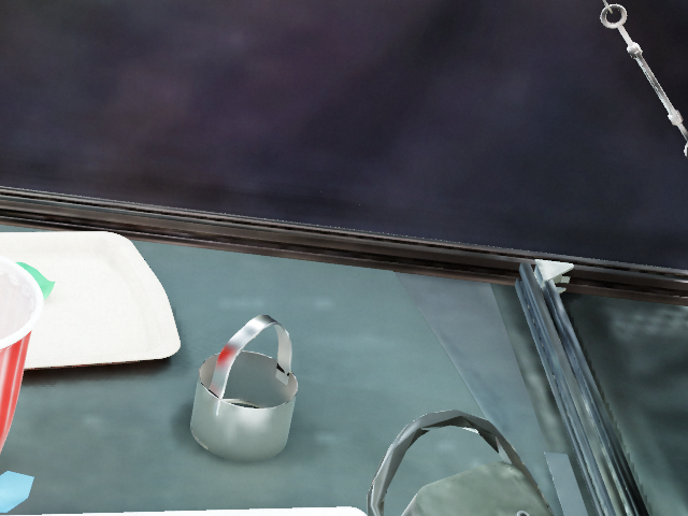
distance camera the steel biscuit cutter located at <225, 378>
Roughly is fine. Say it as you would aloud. seventy-six centimetres
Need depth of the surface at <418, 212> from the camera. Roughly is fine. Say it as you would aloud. one hundred one centimetres
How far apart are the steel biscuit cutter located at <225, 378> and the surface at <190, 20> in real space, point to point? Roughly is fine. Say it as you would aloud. twenty-eight centimetres
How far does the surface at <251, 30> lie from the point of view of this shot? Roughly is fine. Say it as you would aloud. ninety-three centimetres
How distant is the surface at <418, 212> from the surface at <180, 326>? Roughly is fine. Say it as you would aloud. twenty-one centimetres
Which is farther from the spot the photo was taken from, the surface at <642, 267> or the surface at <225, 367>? the surface at <642, 267>
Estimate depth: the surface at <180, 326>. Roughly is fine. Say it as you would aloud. eighty-eight centimetres
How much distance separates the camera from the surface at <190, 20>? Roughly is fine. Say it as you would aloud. ninety-two centimetres
